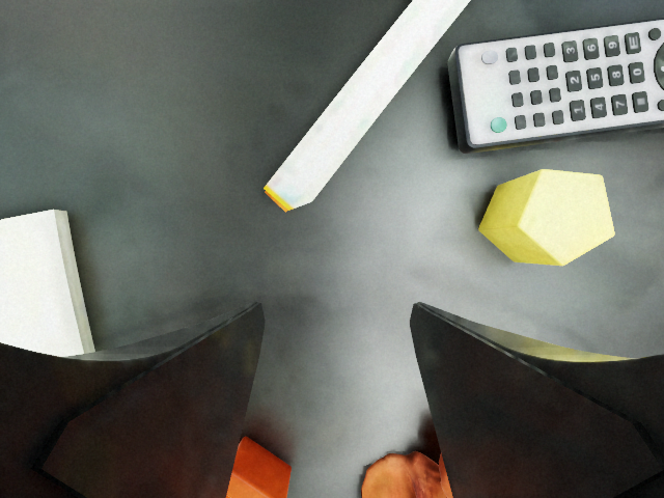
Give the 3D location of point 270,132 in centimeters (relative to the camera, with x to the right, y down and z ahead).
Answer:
(-3.2, -6.0, 18.6)

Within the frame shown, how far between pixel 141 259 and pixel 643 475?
0.20 m

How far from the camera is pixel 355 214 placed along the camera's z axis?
186 mm

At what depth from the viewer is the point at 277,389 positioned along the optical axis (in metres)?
0.19

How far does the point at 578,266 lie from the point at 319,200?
0.14 m

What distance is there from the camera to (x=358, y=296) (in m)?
0.19

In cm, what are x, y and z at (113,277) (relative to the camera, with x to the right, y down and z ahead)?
(-11.2, 1.5, 18.5)

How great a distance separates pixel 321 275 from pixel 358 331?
0.04 metres

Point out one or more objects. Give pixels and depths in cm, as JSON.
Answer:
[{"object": "silver black remote", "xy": [554, 73], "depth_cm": 16.5}, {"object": "long white strip", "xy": [291, 183], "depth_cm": 18.1}, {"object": "yellow block", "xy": [533, 219], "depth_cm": 14.8}]

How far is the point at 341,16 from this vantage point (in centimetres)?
18.6

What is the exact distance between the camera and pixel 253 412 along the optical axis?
186mm

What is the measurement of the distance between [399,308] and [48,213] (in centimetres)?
18.0

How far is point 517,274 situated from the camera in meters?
0.19

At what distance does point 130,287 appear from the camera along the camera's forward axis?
185 mm

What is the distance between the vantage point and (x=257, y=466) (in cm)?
17.0
